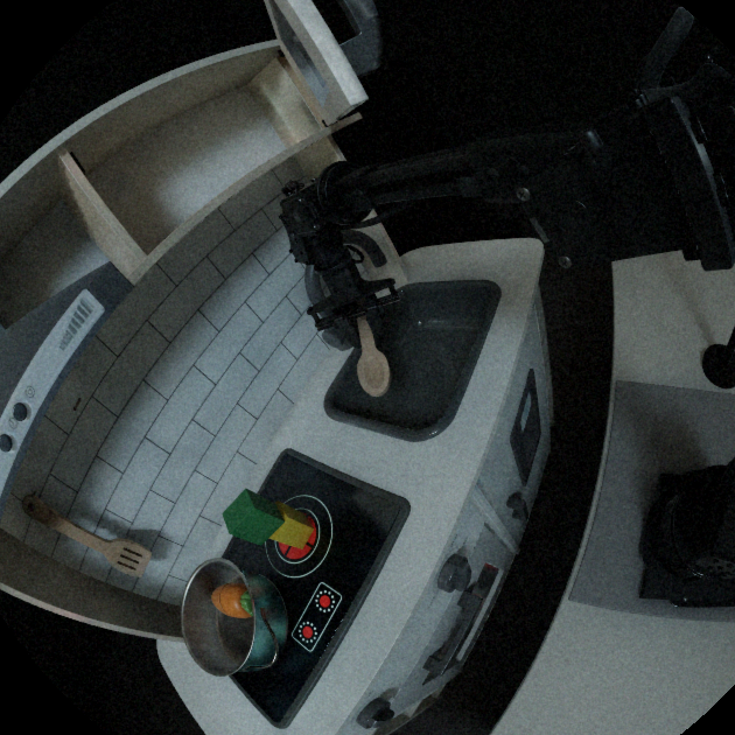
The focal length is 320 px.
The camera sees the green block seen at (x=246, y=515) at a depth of 23.3 cm.
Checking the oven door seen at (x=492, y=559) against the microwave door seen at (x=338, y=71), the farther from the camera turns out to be the oven door.
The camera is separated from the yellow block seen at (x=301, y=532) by 27.4 cm.
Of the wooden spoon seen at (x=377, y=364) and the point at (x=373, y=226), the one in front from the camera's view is the wooden spoon seen at (x=377, y=364).
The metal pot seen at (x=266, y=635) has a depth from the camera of 19.5 cm.
